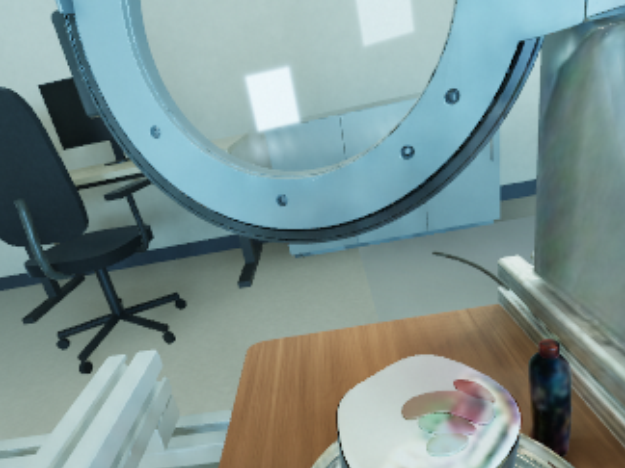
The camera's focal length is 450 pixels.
the small dark cylinder at (x=558, y=380) or pixel (x=409, y=120) nearer to camera Answer: small dark cylinder at (x=558, y=380)
Need depth of pixel (x=332, y=336) from the camera. Give it in cm. Number only. Answer: 34.6
Tell me the distance from the viewpoint to pixel (x=72, y=20). Give it in cm. Number only. Answer: 26.4
